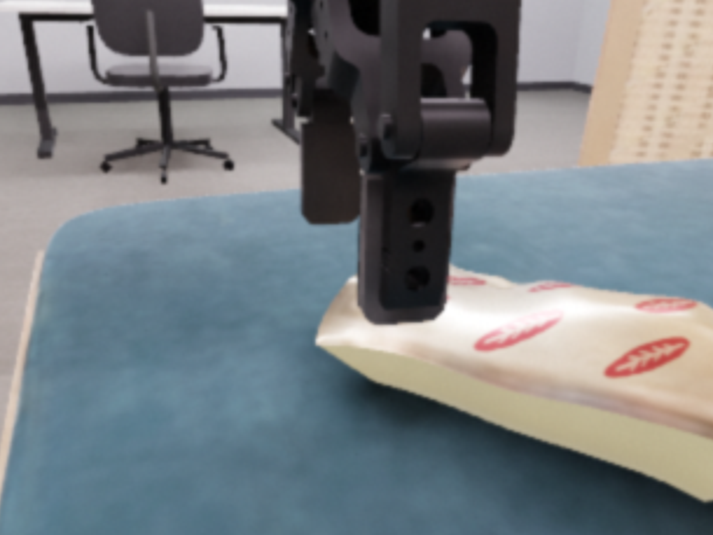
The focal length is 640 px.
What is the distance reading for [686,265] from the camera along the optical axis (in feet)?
1.07

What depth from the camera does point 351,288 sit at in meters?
0.23

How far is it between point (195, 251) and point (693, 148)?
635mm

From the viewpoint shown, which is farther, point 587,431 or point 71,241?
point 71,241

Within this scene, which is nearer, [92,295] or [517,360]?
[517,360]

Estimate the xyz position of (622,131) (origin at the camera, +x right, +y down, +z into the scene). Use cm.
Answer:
(30.7, -15.4, 73.0)

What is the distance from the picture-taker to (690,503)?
0.17 meters

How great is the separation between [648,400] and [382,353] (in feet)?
0.26

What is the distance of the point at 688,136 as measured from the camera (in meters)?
0.73

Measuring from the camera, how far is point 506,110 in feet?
0.40

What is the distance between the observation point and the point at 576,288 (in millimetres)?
219

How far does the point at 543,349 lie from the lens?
0.628 ft

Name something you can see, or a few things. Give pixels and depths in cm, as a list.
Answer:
- food packet (566,384): 17.9 cm

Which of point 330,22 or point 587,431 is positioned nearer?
point 330,22

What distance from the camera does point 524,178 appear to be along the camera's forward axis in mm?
472

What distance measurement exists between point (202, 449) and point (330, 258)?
0.497 ft

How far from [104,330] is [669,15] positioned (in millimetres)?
678

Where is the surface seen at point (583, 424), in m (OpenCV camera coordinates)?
(0.064, 0.045, 0.178)
